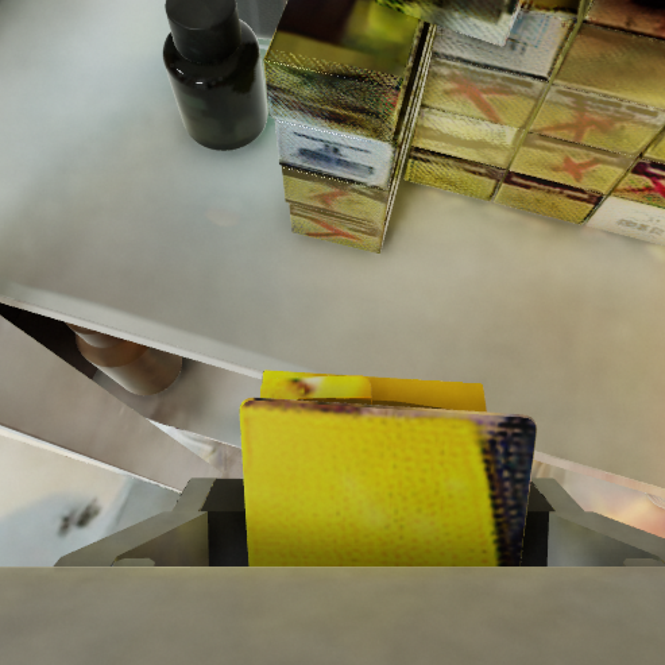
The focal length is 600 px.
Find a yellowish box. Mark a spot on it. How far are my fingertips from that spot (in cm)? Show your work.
Where the fingertips would meet: at (370, 510), depth ~ 12.1 cm
Yellowish box: at (513, 107), depth ~ 24.7 cm
Forward = object depth - fingertip depth = 24.7 - 12.1 = 12.6 cm
Right of the fingertips ~ 6.8 cm
Down from the fingertips ~ -12.1 cm
Total distance = sqrt(forward**2 + right**2 + down**2) = sqrt(12.6**2 + 6.8**2 + (-12.1)**2) = 18.7 cm
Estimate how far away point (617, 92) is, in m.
0.226
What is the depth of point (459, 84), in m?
0.245
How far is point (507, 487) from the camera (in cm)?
8.4
